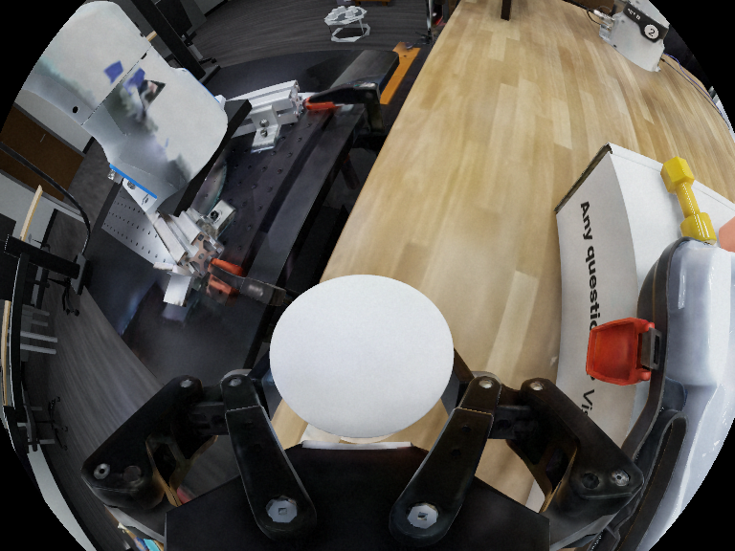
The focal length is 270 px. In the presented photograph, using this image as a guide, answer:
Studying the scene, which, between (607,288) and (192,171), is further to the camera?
(192,171)

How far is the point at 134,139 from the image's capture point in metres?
0.17

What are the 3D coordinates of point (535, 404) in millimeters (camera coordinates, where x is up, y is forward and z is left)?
(-42, 70, -55)

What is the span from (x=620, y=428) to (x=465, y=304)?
6.49 inches

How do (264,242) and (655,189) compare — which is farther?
(264,242)

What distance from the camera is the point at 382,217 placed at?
0.27 m

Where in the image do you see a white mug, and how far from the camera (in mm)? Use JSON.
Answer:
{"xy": [361, 390], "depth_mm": 90}

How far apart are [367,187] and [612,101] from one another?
0.46m

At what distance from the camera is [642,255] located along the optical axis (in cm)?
10.5

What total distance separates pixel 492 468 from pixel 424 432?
3.03 inches

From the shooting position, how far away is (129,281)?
319mm

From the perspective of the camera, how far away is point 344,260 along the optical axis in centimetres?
26.2

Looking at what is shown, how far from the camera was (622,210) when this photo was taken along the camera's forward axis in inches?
4.69

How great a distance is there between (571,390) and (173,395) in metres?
0.25

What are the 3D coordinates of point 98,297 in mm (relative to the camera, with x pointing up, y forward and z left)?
(-41, 337, 517)

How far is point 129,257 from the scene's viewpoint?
13.15 inches

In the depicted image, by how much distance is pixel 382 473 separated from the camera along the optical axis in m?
0.05

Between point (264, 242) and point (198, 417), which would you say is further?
point (264, 242)
